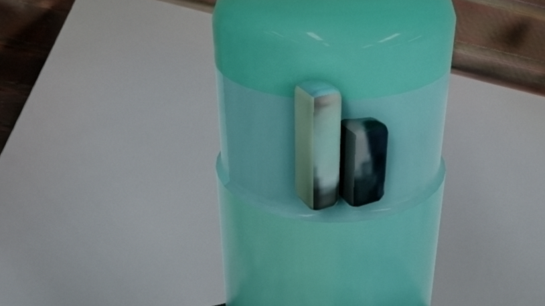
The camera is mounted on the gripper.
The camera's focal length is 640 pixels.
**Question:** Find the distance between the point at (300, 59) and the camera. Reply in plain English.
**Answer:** It's roughly 137 mm from the lens.

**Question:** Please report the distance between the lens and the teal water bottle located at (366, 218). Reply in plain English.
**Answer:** Maybe 154 mm.

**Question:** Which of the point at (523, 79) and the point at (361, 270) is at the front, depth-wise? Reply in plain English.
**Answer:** It's the point at (361, 270).

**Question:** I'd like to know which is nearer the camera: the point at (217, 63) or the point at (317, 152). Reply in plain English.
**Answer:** That would be the point at (317, 152).

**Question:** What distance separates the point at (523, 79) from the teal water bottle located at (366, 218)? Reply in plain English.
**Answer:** approx 618 mm

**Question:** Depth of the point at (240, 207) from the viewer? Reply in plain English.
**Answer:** Around 165 mm.

